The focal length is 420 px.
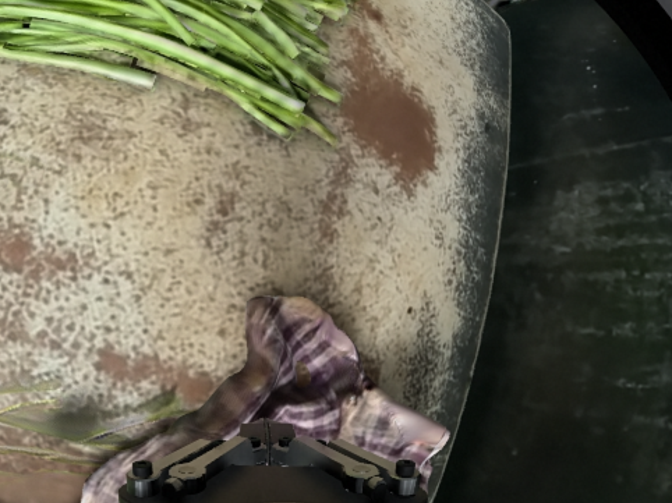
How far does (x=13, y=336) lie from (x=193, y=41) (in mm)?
179

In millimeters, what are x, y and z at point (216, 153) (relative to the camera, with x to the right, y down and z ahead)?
(-65, -55, 225)

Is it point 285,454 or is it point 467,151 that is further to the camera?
point 467,151

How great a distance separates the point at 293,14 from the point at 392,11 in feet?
0.371

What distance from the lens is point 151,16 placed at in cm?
18.7

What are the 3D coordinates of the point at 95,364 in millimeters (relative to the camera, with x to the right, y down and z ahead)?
(-119, 56, 181)

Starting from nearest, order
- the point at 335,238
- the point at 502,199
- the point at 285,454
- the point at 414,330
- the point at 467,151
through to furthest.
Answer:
the point at 285,454
the point at 335,238
the point at 414,330
the point at 467,151
the point at 502,199

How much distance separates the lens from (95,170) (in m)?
0.188

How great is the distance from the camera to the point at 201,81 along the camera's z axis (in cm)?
21.4

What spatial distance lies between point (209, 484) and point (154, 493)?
0.019m

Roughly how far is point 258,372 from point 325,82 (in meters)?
0.189

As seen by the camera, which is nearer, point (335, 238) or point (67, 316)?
point (67, 316)

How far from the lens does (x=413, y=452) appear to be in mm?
239

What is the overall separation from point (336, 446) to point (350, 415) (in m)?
0.112

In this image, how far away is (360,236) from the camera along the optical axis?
27.4cm

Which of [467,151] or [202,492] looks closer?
[202,492]

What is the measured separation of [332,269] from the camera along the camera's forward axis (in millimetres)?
261

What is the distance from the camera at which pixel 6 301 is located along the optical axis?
15.8cm

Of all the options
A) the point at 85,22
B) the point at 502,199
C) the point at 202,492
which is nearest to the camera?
the point at 202,492

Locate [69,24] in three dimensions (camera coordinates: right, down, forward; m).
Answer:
(-0.134, -0.126, 0.170)

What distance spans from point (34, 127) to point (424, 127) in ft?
0.874

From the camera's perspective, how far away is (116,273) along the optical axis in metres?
0.191

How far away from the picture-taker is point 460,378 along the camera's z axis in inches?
12.74
